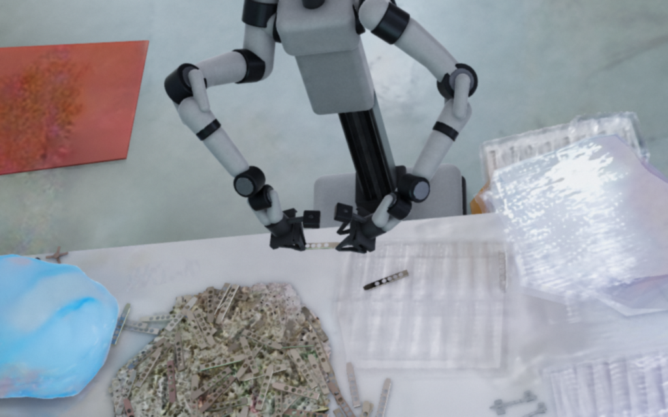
Query: What is the distance between the camera and pixel (561, 176) (meters)?
Result: ~3.60 m
Query: What is the distance between the camera and the clear plastic trays located at (388, 324) (meters)?
Result: ~3.65 m
Query: What is the distance between the camera and pixel (306, 309) (meters)?
Result: ~3.72 m
